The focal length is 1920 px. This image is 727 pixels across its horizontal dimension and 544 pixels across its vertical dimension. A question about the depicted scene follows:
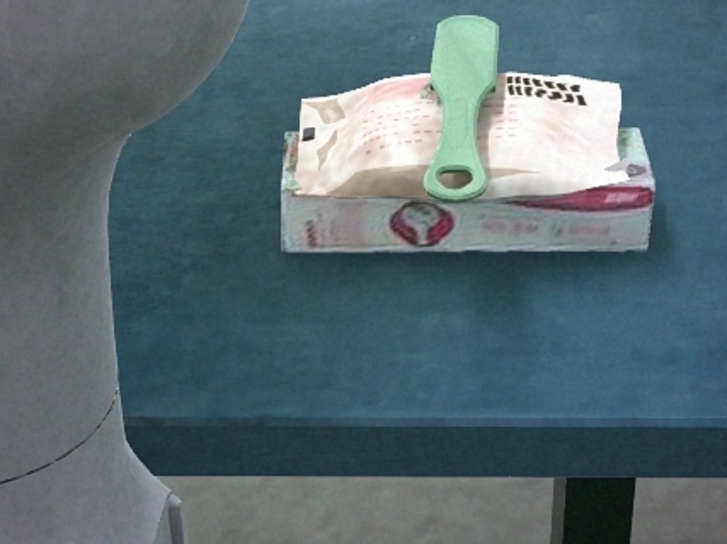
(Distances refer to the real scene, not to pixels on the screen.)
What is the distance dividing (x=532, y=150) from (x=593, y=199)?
44 mm

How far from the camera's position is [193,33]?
504 mm

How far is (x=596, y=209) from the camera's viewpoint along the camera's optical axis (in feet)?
3.26

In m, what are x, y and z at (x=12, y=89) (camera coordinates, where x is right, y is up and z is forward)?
(-0.090, 0.047, 0.495)

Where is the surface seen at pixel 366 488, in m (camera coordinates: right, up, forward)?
(0.004, -0.227, 2.011)

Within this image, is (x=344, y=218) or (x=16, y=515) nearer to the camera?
(x=16, y=515)

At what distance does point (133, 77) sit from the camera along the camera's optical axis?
0.50 meters

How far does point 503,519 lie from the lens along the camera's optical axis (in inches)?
77.55

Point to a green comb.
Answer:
(460,85)

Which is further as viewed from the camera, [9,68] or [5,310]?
[5,310]

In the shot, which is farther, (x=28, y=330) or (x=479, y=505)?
(x=479, y=505)

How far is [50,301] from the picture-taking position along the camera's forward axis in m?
0.61

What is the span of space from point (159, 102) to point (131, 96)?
1.3 cm

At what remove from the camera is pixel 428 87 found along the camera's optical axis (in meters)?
1.01

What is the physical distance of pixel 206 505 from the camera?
1.99 metres

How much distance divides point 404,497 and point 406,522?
0.04 m

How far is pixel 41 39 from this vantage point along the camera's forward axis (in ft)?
1.58

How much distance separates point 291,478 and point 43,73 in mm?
1560
